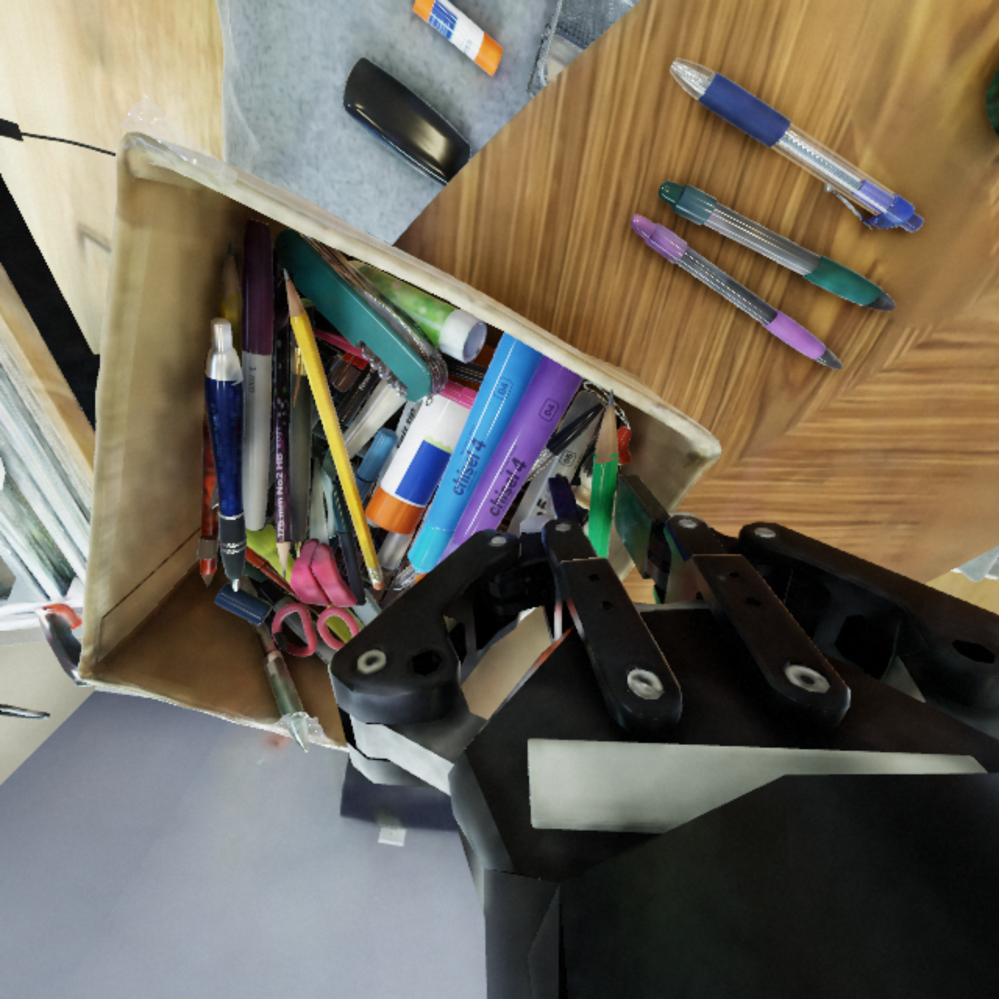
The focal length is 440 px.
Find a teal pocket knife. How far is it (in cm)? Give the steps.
Pixel: (419, 367)
Edge pixels: (285, 229), (438, 393)
Apparent span = sqrt((438 - 285)**2 + (393 - 229)**2) = 224 px
Actual span ~ 9.0 cm
Distance from the camera = focal length * actual span / apparent span = 440 * 9.0 / 224 = 17.7 cm
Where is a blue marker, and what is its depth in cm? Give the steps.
Pixel: (494, 403)
Edge pixels: (463, 426), (497, 443)
Apparent span = sqrt((497 - 463)**2 + (443 - 426)**2) = 38 px
Actual span ~ 1.6 cm
Distance from the camera = focal length * actual span / apparent span = 440 * 1.6 / 38 = 18.5 cm
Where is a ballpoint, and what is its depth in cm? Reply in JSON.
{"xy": [220, 394], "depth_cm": 17.5}
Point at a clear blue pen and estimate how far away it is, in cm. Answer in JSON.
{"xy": [870, 191], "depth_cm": 19.7}
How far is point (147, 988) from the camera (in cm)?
104.7
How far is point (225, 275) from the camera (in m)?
0.17
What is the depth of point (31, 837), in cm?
123.8
